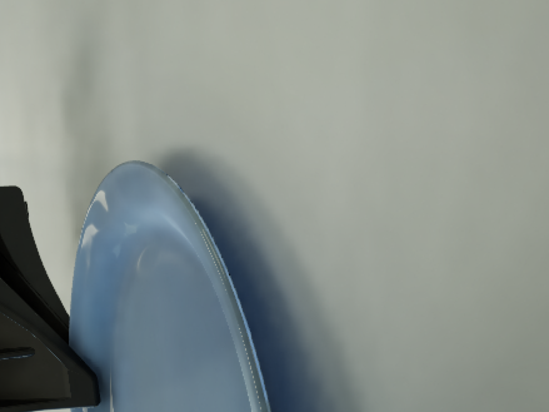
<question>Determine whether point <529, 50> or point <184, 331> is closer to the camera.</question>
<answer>Point <529, 50>.</answer>
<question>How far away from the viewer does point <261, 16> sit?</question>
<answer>Approx. 5.5in.</answer>
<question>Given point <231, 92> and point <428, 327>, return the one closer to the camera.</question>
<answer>Point <428, 327>.</answer>
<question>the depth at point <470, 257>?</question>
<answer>Approx. 3.7in.</answer>
